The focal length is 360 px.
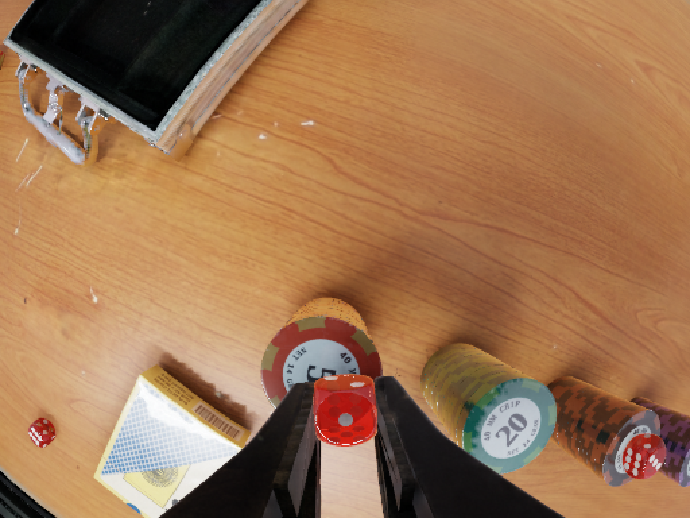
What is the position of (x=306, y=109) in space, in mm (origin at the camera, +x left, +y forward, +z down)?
(21, 182, -80)

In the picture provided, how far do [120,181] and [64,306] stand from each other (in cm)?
8.8

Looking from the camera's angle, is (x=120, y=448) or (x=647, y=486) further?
(x=647, y=486)

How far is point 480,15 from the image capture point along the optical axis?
0.608 feet

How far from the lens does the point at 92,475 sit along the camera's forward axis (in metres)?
0.173

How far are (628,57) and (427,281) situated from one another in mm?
247

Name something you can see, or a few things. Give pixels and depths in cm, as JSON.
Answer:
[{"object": "red die", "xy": [353, 410], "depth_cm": 8.3}]

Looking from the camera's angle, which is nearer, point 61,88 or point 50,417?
point 61,88

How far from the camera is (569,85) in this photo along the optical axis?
0.185m

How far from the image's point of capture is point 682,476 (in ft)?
0.362

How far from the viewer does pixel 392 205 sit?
7.12 inches

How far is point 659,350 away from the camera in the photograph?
181 mm

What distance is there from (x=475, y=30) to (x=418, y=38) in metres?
0.040

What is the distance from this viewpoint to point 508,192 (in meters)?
0.182

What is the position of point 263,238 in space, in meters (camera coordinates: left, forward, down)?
(0.042, 0.179, -0.011)

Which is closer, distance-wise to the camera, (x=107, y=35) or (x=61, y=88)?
(x=61, y=88)

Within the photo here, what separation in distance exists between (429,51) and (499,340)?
0.170 metres

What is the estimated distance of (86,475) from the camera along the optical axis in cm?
17.2
